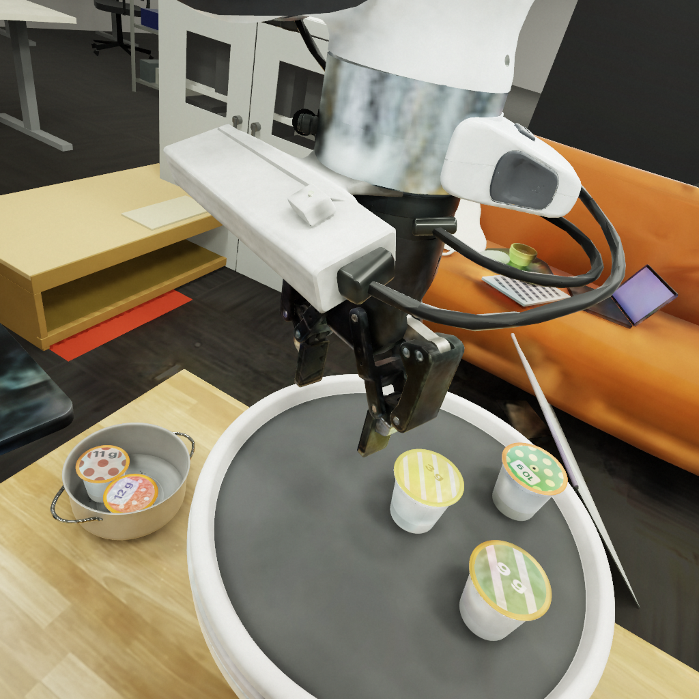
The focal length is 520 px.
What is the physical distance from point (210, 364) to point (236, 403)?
1.237 m

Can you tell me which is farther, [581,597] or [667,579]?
[667,579]

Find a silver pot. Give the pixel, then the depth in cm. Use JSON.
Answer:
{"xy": [156, 463], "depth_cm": 60.7}

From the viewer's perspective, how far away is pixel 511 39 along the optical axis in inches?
8.61

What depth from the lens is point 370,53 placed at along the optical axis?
0.213 metres

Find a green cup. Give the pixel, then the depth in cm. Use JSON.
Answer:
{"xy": [517, 257], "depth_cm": 198.3}

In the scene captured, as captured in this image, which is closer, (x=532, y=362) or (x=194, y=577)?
(x=194, y=577)

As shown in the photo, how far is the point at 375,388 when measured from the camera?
30.8cm

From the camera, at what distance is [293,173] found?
8.63 inches

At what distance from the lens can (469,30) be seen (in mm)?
204

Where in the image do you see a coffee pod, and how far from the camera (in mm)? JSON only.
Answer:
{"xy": [422, 472], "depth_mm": 367}

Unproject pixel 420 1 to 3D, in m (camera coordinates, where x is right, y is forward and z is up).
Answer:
(0.027, 0.199, 0.133)

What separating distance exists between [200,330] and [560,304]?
6.513 ft

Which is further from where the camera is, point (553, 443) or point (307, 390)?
point (553, 443)

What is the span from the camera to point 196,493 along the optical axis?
35.3 centimetres

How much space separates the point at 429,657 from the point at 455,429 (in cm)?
20.6

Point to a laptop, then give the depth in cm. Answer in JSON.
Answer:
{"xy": [646, 289], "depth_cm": 183.3}

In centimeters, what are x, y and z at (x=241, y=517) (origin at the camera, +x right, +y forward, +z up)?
(-7.4, 35.9, -11.6)

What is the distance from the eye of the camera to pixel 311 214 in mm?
190

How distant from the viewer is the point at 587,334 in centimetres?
173.5

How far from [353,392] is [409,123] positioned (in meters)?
0.302
